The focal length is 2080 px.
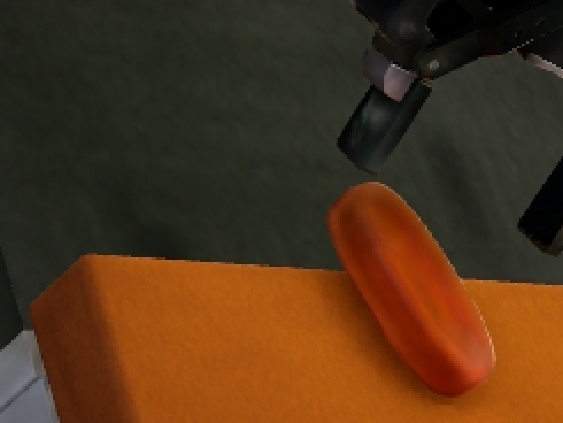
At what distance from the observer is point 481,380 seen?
29.59 inches

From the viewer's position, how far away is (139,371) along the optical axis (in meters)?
0.672

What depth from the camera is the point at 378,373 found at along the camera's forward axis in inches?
29.23

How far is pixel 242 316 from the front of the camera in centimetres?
71.5

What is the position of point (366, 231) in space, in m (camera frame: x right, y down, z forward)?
(0.031, 0.007, 0.752)

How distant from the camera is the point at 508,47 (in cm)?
69.7

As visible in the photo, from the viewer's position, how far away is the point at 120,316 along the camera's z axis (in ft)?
2.232

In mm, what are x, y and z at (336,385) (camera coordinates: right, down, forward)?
(19, 61, 726)

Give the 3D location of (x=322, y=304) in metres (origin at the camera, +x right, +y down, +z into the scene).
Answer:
(0.015, 0.033, 0.744)

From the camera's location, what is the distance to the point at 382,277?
747 millimetres

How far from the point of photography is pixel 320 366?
28.58 inches

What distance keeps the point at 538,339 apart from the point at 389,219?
0.094m

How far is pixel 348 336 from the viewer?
0.743 m
